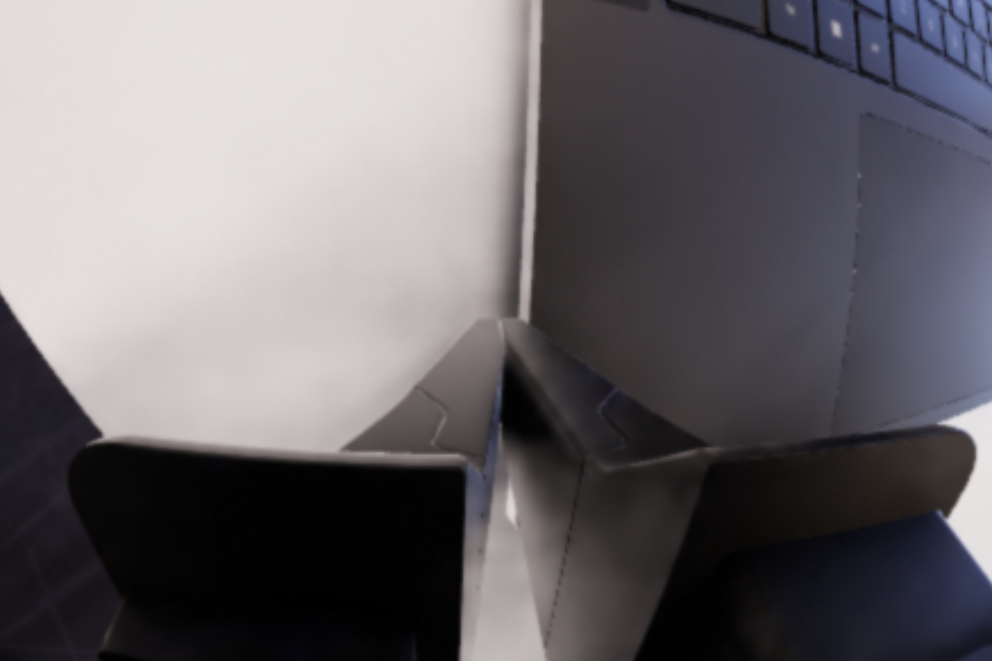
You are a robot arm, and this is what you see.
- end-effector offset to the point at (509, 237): right 3 mm, up 16 mm and forward 16 mm
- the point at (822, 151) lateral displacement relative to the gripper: right 82 mm
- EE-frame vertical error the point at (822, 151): up 34 mm
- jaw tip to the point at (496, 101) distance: 48 mm
